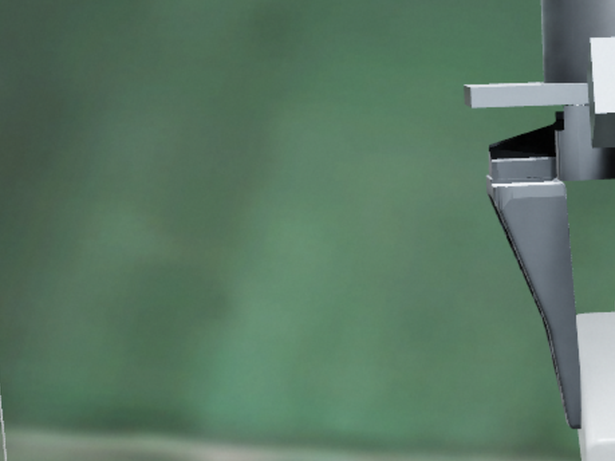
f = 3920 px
Input: Is the distance from the camera to pixel (547,129) greater than the distance to pixel (74,122)? Yes or no?
Output: no
Input: If you stretched a string from pixel (472,436) straight to pixel (74,122), how long would it be? Round it. Tell me briefly.
Output: As the crow flies, pixel (472,436) to pixel (74,122) is 0.4 m.
Input: I need to know: is pixel (172,446) nearer the camera than pixel (548,170) is? Yes or no?
Output: no
Input: Please report the distance between the lens and pixel (298,272). Round it. Tell me briefly.
Output: The camera sees pixel (298,272) at a depth of 2.2 m.
Input: What distance separates pixel (472,436) from the camera? Round it. Tell me briefly.
Output: Relative to the camera, pixel (472,436) sits at a depth of 2.1 m.
Input: So how far away from us is pixel (308,89) in this picture? Round it. Tell me briefly.
Output: From where the picture was taken, pixel (308,89) is about 2.4 m away.
Input: If I drew a straight line from pixel (308,89) to pixel (172,446), how long would it be? Round it. Tell me briefly.
Output: A straight line from pixel (308,89) to pixel (172,446) would be 0.3 m long.
